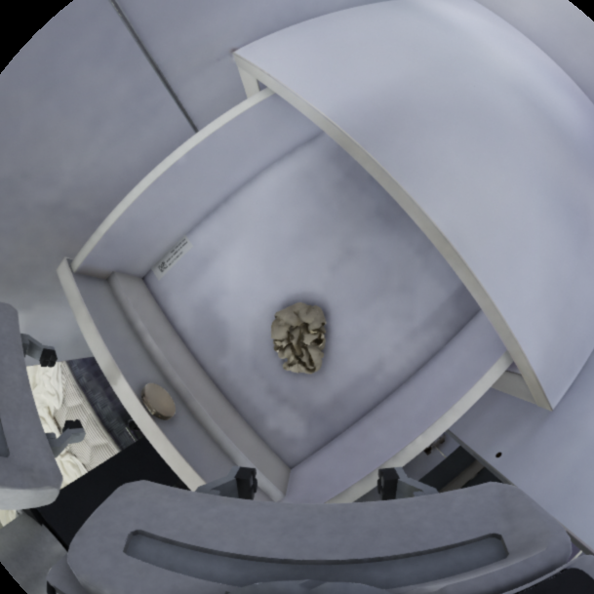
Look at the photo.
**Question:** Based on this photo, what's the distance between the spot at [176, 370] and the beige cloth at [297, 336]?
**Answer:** 15.2 centimetres

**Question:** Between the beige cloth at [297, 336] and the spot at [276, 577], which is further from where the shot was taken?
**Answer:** the beige cloth at [297, 336]

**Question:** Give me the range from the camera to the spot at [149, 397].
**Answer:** 23.7 centimetres

